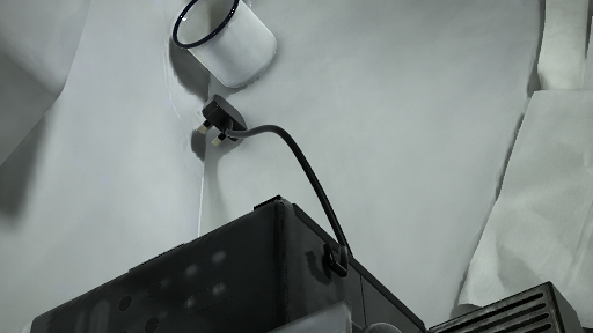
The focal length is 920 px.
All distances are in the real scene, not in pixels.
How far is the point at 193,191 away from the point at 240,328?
20.18 inches

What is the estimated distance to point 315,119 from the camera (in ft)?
3.051

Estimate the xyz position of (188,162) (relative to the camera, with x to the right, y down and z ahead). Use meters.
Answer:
(-0.115, -0.004, 0.975)

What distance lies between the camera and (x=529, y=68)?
2.606 ft

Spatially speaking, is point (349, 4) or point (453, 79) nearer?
point (453, 79)

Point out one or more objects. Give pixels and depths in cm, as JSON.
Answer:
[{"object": "white mug", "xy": [229, 53], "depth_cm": 100.5}]

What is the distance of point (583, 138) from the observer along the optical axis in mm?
700

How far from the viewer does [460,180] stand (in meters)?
0.767

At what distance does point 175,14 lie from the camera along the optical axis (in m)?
1.087

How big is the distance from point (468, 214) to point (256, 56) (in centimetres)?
37.1

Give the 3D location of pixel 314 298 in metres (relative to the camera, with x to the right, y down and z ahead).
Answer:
(0.009, 0.070, 0.482)

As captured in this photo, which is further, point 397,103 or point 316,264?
point 397,103

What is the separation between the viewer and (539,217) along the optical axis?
688 mm

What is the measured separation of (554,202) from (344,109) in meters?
0.282

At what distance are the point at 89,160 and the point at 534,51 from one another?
408 mm

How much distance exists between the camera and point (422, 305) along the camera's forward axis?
71.6cm

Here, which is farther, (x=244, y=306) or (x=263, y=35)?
(x=263, y=35)

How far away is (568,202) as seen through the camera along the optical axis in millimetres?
680
